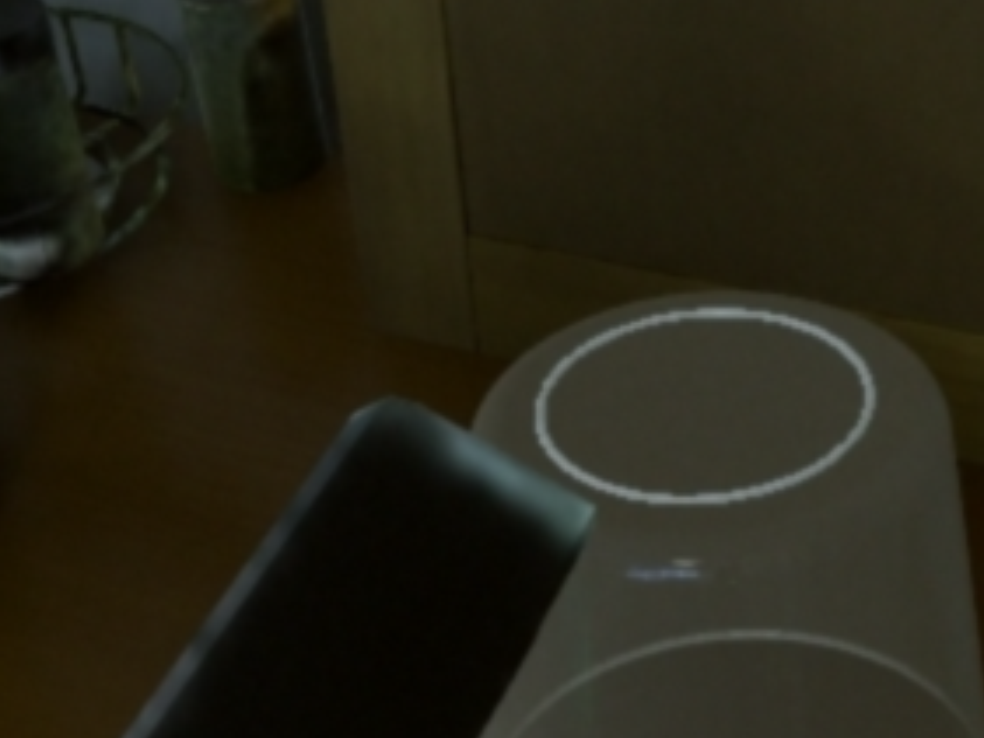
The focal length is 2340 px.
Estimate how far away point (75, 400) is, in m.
0.756
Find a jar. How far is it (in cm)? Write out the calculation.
Location: (243, 71)
Endpoints: (193, 70), (307, 44)
Apparent size = sqrt((307 - 193)**2 + (70 - 44)**2) = 117 px
Real size ~ 4.1 cm
Distance from the camera = focal length * real size / apparent size = 2340 * 4.1 / 117 = 82.0 cm
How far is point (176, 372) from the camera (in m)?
0.764
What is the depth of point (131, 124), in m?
0.884
